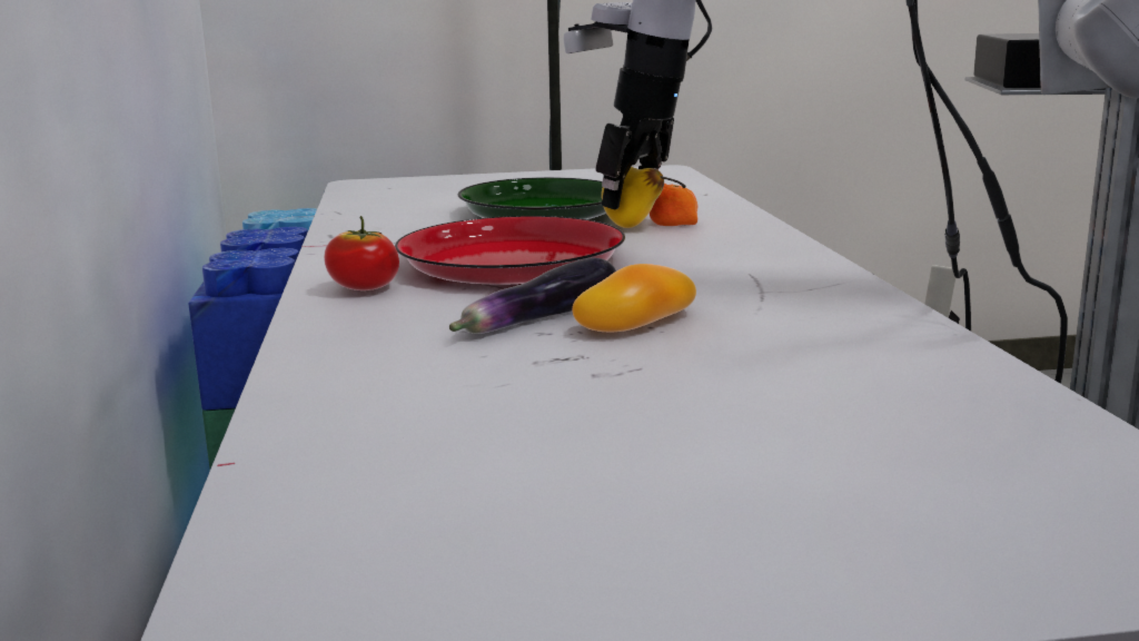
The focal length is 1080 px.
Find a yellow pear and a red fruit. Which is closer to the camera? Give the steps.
Yellow pear: pixel (631, 203), depth ≈ 131.1 cm
Red fruit: pixel (372, 266), depth ≈ 105.5 cm
Depths: 105.5 < 131.1
Closer: red fruit
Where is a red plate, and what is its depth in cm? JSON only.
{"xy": [465, 246], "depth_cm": 125.4}
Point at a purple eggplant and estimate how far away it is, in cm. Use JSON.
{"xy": [498, 315], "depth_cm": 93.1}
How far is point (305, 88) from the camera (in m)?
2.099
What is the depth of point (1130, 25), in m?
0.935
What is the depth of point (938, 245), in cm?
239.0
